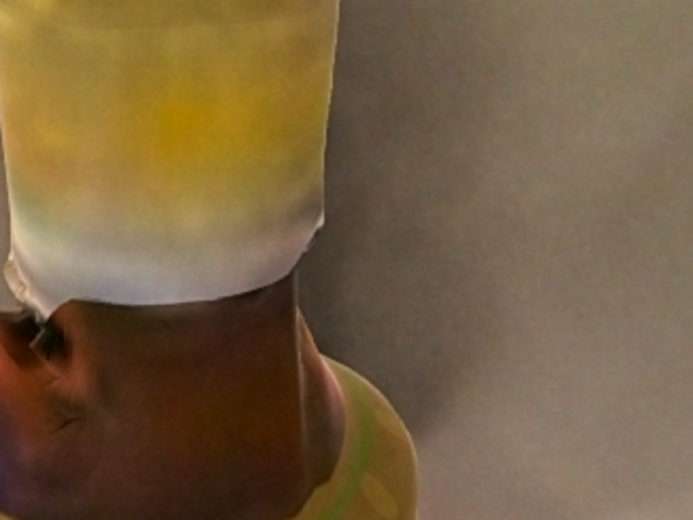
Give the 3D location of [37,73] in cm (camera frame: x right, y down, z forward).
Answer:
(-2.6, -1.5, 7.1)

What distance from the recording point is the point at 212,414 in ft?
0.280

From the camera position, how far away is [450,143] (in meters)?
0.129

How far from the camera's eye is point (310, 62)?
0.260 ft

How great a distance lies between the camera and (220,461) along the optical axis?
0.086m

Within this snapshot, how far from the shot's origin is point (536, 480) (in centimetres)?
16.4

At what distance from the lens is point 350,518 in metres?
0.098

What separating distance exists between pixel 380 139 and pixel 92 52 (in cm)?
6.2

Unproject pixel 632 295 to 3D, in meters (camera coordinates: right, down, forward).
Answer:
(0.041, 0.006, 0.147)

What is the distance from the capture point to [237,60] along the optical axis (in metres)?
0.072

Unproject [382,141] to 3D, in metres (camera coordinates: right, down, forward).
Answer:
(0.004, -0.016, 0.127)

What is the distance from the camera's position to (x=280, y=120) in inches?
3.06

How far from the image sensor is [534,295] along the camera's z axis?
0.472 feet
